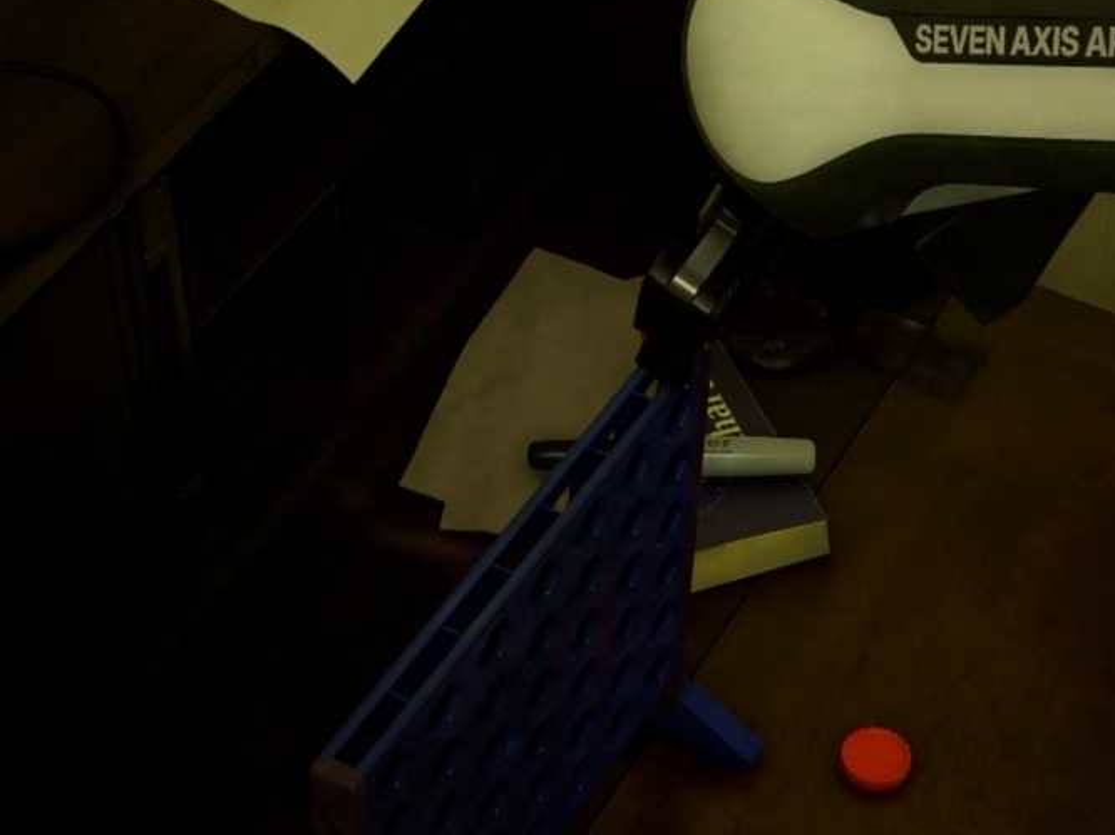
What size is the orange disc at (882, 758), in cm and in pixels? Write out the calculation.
Actual span ~ 3.1 cm
Edges: (840, 758), (910, 758)
Span in the image = 910 - 840 = 70 px
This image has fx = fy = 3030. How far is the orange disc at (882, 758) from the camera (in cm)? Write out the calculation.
Depth = focal length * actual span / span in the image = 3030 * 3.1 / 70 = 134.2 cm
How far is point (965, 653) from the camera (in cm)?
140.8
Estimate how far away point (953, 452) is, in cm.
150.2
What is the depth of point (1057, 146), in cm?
76.4
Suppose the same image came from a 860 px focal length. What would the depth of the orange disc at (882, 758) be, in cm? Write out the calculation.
Depth = focal length * actual span / span in the image = 860 * 3.1 / 70 = 38.1 cm
